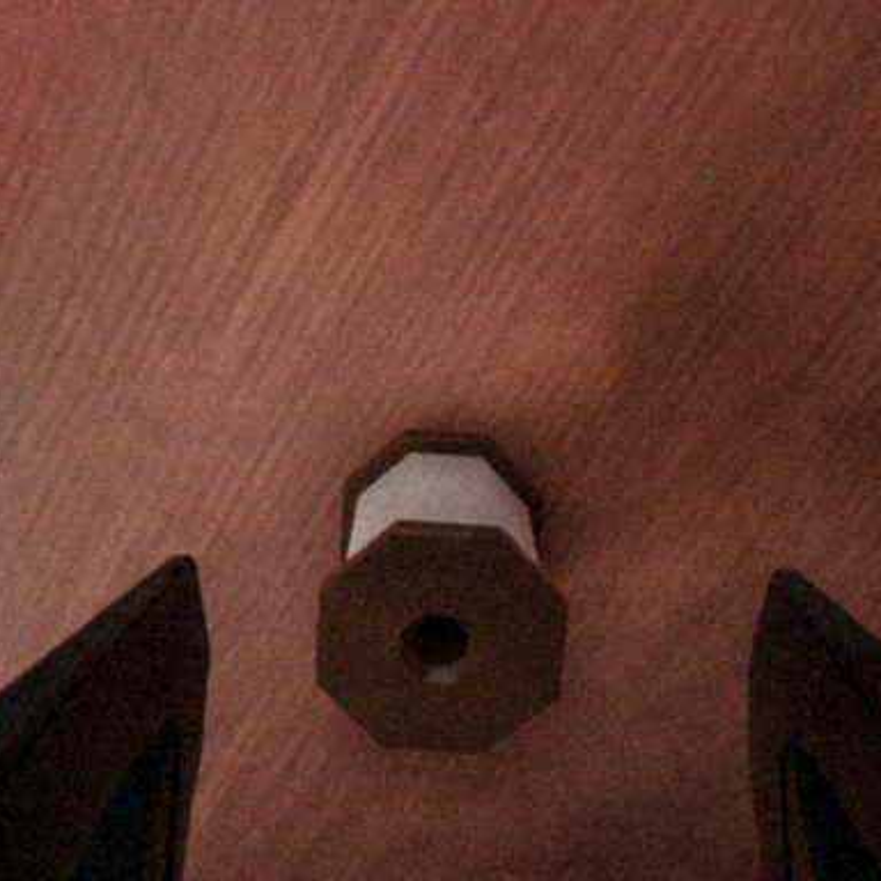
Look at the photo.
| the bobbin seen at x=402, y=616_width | 1.0 inches |
